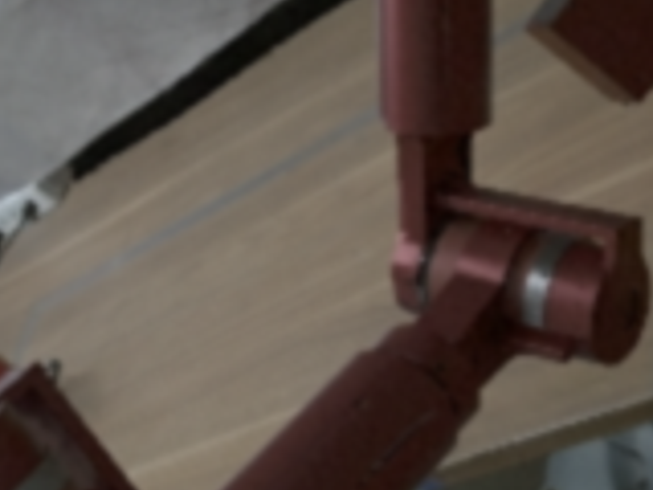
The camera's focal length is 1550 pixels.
quick q: the white power outlet box at (34, 193) farther from cam than the spot at (442, 349)? (yes/no)
Answer:
Yes
whats closer to the camera the spot at (516, 479) or the spot at (479, 18)
Answer:
The spot at (479, 18)
is the spot at (291, 467) further away than 60 inches from cam
(yes/no)
Answer:
No
distance from camera to the spot at (385, 414) (inches)?
Answer:
31.0 inches
Find which of the spot at (487, 116) and the spot at (79, 165) lies farther from the camera.
Answer:
The spot at (79, 165)
